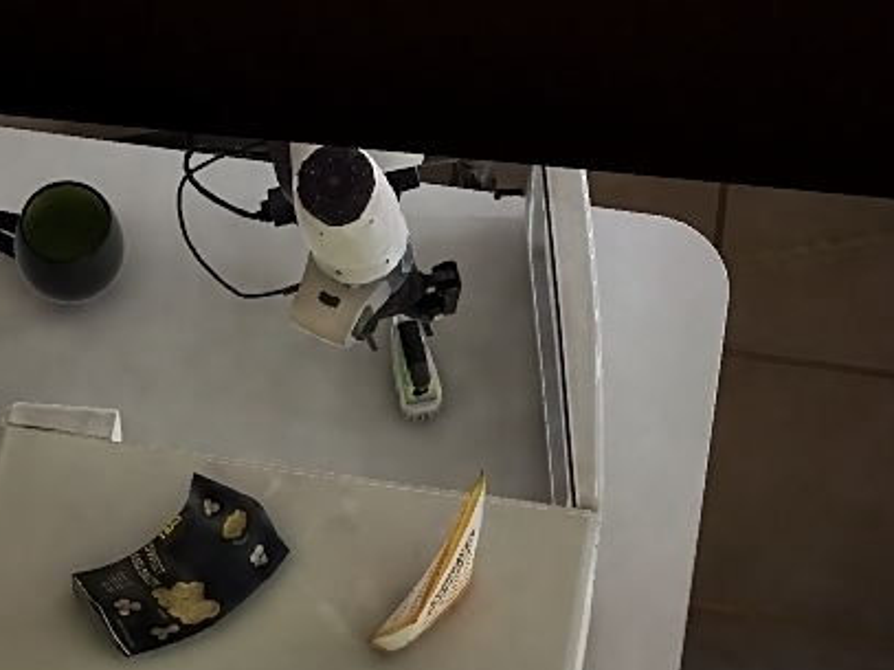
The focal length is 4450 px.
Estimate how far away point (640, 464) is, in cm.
420.4
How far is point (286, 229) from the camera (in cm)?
431.7
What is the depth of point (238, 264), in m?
4.306
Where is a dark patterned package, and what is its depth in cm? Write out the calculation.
Location: (146, 585)
Opposite edges: (103, 634), (258, 504)
Size in the image = √((258 - 103)² + (634 - 504)²) = 202 px
True size ≈ 17.5 cm
Distance from the camera = focal length × true size / size in the image = 4450 × 17.5 / 202 = 385.5 cm
